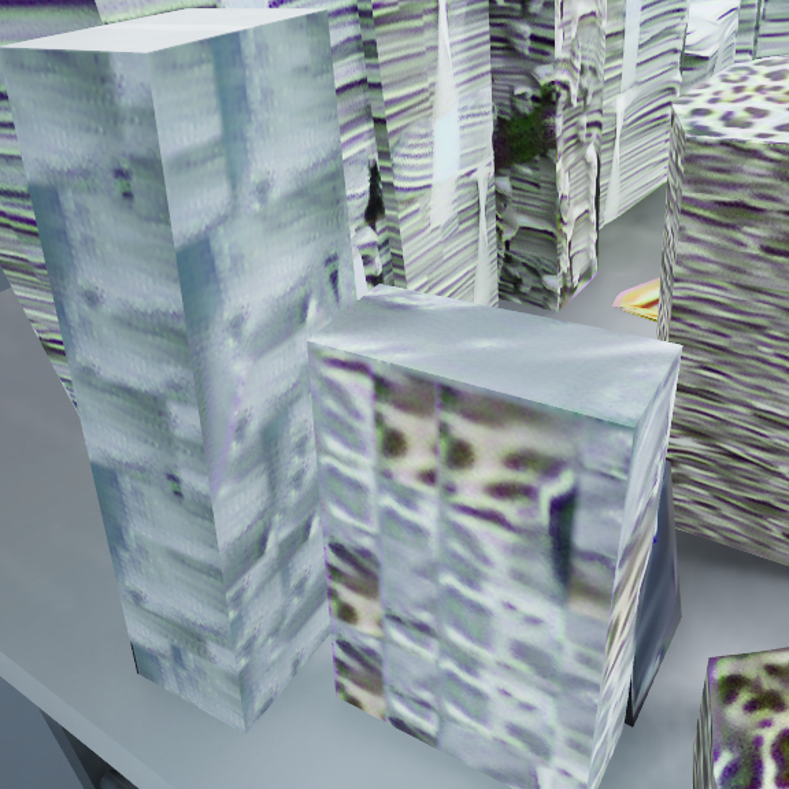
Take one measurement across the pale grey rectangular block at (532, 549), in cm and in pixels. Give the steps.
Real size ≈ 13.7 cm
Endpoints: (320, 516), (649, 568)
Size in pixels = √((649 - 320)² + (568 - 516)²) = 333 px
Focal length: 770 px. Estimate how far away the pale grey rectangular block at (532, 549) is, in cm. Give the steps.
Distance from the camera = focal length · real size / size in pixels = 770 · 13.7 / 333 = 31.7 cm
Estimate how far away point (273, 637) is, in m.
0.369
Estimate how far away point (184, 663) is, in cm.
37.2
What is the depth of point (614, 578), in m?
0.264
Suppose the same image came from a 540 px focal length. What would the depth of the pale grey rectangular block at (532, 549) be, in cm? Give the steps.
Distance from the camera = focal length · real size / size in pixels = 540 · 13.7 / 333 = 22.2 cm
